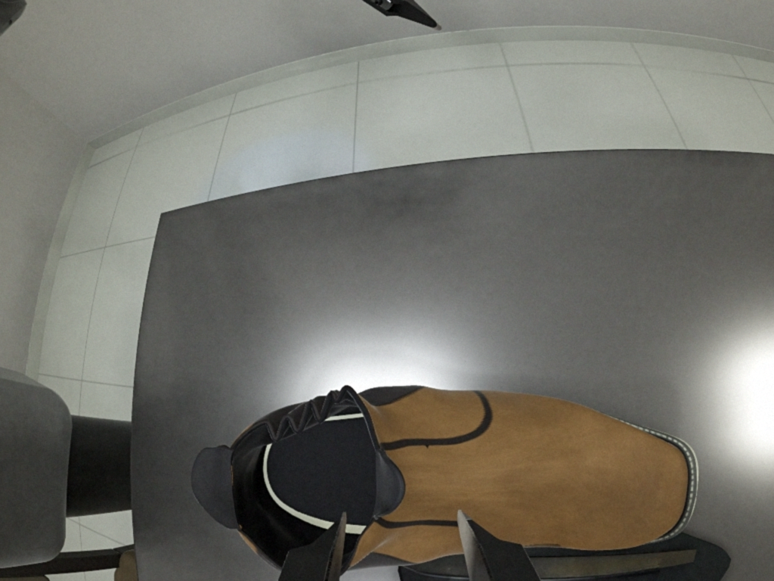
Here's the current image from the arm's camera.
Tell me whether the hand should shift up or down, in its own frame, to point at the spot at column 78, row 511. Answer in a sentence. To aim directly at the spot at column 78, row 511, the end effector must shift, in its own frame, down.
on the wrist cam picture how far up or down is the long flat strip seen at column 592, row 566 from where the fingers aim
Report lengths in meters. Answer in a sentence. The vertical component of the long flat strip seen at column 592, row 566's offset from the gripper axis, in the wrist image, is 0.12 m down.
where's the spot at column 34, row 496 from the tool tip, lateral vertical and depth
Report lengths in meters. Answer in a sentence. To touch the spot at column 34, row 496, the robot must shift its gripper 0.34 m left, 0.12 m down and 0.11 m forward.
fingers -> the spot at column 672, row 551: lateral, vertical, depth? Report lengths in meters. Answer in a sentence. To bring the fingertips to the spot at column 672, row 551, the gripper must move 0.21 m right, 0.12 m down and 0.08 m forward.
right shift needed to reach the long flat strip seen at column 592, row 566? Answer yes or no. yes
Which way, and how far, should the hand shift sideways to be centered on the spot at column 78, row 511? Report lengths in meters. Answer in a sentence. In the left-right direction, the spot at column 78, row 511 is displaced from the claw by 0.36 m left.
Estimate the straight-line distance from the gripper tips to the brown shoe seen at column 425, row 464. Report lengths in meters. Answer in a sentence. Measured from the fingertips, the brown shoe seen at column 425, row 464 is 0.05 m away.
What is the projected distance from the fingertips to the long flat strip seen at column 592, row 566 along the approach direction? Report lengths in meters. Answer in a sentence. Along the tool axis, the long flat strip seen at column 592, row 566 sits beyond the tool tip by 0.09 m.
